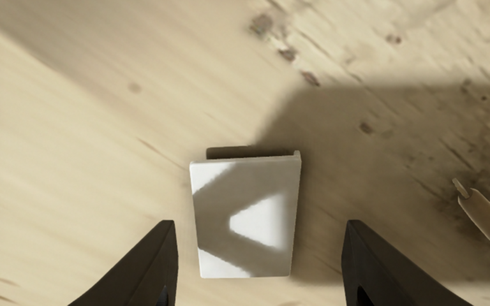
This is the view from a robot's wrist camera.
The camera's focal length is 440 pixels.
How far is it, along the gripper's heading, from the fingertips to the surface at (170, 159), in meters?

0.010 meters

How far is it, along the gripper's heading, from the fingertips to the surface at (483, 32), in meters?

0.007 meters

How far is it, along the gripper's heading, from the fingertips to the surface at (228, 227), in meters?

0.006 meters

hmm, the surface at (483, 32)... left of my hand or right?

right

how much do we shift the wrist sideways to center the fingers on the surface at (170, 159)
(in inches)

left by 0.8 inches

